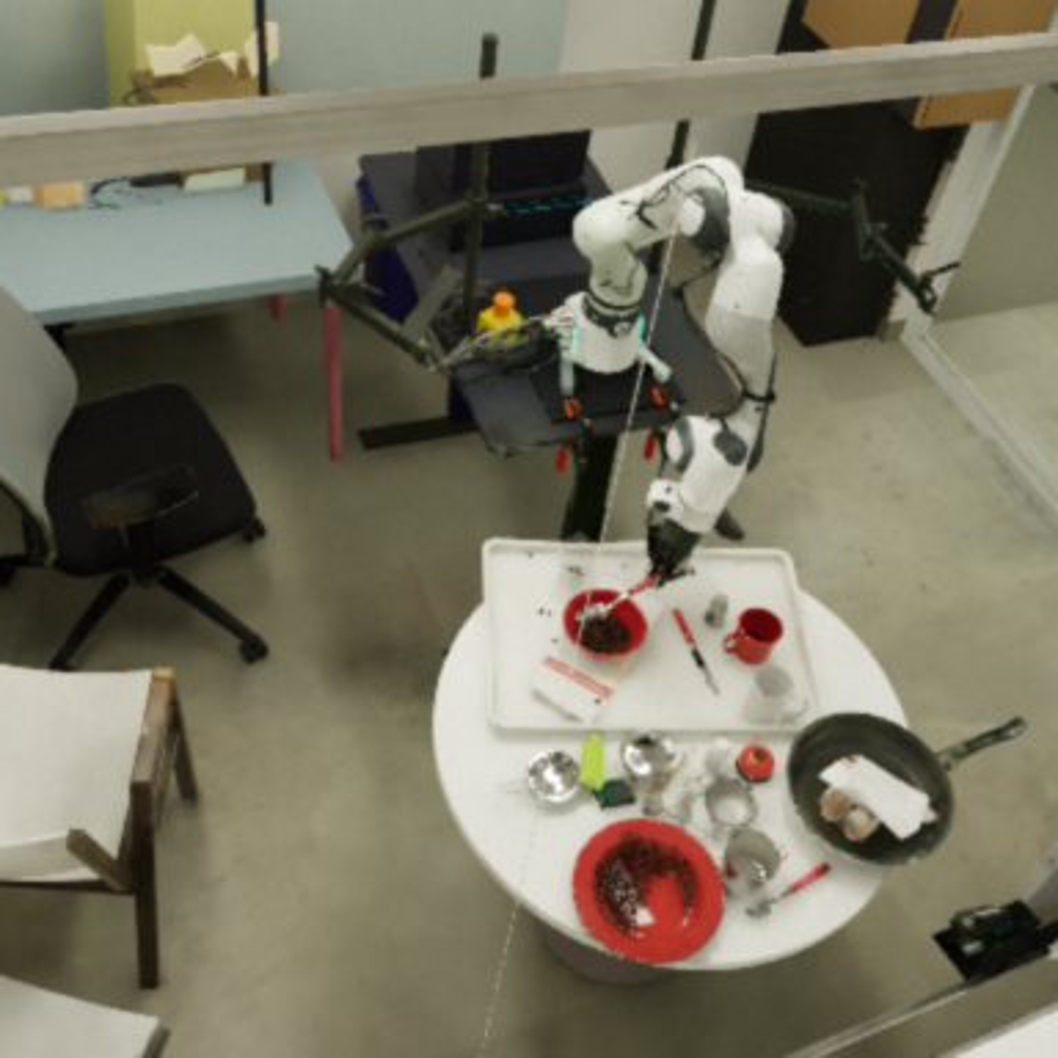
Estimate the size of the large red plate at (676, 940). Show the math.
True size ~ 26.0 cm
Edges: (571, 891), (724, 891)
Apparent size = 724 - 571 = 153 px
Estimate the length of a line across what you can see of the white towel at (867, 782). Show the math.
True size ~ 17.3 cm
Edges: (838, 760), (920, 822)
Apparent size = sqrt((920 - 838)**2 + (822 - 760)**2) = 103 px
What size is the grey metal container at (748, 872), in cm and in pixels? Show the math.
True size ~ 10.8 cm
Edges: (730, 887), (767, 837)
Apparent size = sqrt((767 - 730)**2 + (887 - 837)**2) = 62 px
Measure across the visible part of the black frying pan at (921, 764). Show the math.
True size ~ 25.9 cm
Edges: (901, 865), (905, 728)
Apparent size = sqrt((905 - 901)**2 + (865 - 728)**2) = 137 px
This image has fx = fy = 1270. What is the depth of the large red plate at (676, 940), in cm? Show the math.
Distance from the camera = focal length * true size / apparent size = 1270 * 26.0 / 153 = 215.8 cm
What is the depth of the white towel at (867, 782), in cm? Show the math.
Distance from the camera = focal length * true size / apparent size = 1270 * 17.3 / 103 = 213.3 cm
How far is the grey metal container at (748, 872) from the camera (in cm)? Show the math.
Distance from the camera = focal length * true size / apparent size = 1270 * 10.8 / 62 = 221.2 cm
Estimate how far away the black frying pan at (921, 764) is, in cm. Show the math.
Distance from the camera = focal length * true size / apparent size = 1270 * 25.9 / 137 = 240.1 cm
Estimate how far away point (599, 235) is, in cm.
237.8
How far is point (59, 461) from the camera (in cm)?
292.9
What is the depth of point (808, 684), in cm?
246.1
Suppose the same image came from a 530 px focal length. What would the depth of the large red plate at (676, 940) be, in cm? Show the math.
Distance from the camera = focal length * true size / apparent size = 530 * 26.0 / 153 = 90.1 cm
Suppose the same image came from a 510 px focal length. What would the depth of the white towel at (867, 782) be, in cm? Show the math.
Distance from the camera = focal length * true size / apparent size = 510 * 17.3 / 103 = 85.7 cm
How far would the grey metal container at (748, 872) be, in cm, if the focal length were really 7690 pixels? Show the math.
Distance from the camera = focal length * true size / apparent size = 7690 * 10.8 / 62 = 1339.5 cm
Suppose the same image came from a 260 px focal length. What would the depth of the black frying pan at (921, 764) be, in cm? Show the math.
Distance from the camera = focal length * true size / apparent size = 260 * 25.9 / 137 = 49.2 cm
